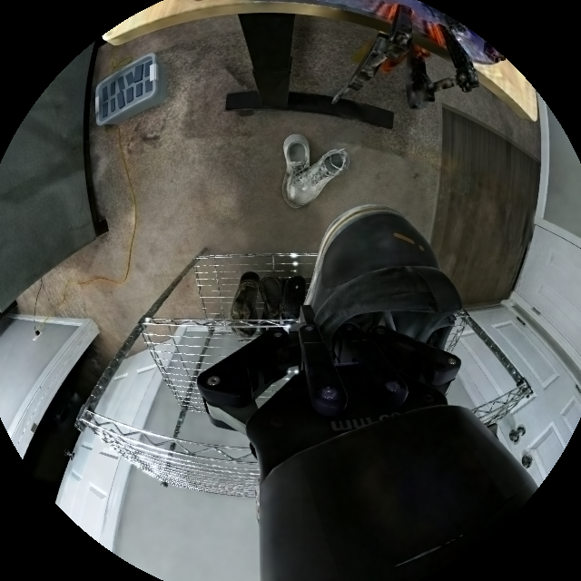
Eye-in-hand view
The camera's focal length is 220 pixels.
Comparing how far the spot at (296, 420) and the metal wire shoe rack at pixel (88, 407) are from the camera, the farther is the metal wire shoe rack at pixel (88, 407).
Looking through the camera, the spot at (476, 213) is about 0.879 m away.
Of the dark brown shoe at pixel (274, 296) and the spot at (498, 274), nearest the camera position is the dark brown shoe at pixel (274, 296).
Taking depth into account, the dark brown shoe at pixel (274, 296) and the metal wire shoe rack at pixel (88, 407) are 0.768 m apart.
The difference in camera distance, the spot at (347, 245) minus the spot at (309, 350), is 0.023 m.
